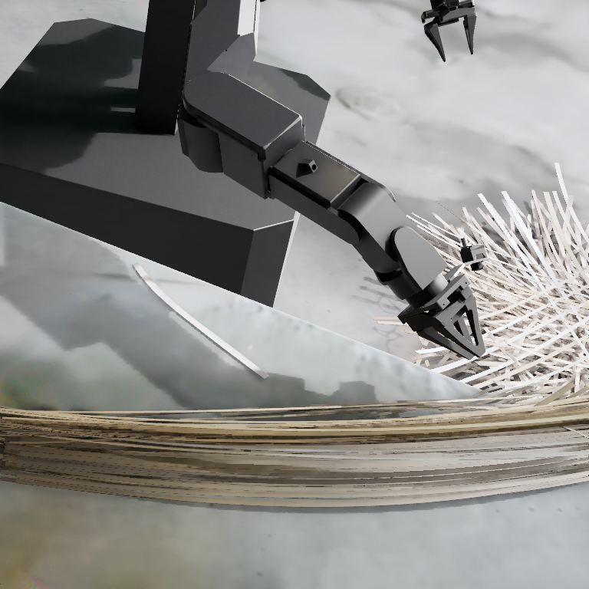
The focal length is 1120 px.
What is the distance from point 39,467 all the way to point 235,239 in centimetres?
75.9

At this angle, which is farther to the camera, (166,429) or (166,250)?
(166,250)

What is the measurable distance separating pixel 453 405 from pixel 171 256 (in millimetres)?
691

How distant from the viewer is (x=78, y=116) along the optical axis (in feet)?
6.887

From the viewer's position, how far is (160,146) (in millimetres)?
2079

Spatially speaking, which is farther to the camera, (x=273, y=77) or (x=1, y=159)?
(x=273, y=77)

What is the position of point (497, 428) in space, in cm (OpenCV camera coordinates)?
(25.0, 16.5, 138.3)

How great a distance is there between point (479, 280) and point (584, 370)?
26.8cm

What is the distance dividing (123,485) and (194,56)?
617mm

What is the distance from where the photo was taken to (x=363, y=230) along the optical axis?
1403mm

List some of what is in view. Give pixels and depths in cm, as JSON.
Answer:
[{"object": "bamboo strip", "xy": [117, 421], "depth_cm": 129.1}, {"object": "single pale loose strip", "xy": [212, 336], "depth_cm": 154.2}, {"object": "strip sheaf", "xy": [514, 455], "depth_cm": 134.9}]

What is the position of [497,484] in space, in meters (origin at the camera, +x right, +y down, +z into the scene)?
(0.254, 0.237, 1.401)

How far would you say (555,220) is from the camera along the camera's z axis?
7.943 feet

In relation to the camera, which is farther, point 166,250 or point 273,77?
point 273,77

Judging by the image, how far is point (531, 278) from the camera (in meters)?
2.341

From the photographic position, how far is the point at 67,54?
2.269 metres

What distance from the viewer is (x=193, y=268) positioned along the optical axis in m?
2.005

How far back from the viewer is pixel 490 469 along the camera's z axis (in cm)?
139.1
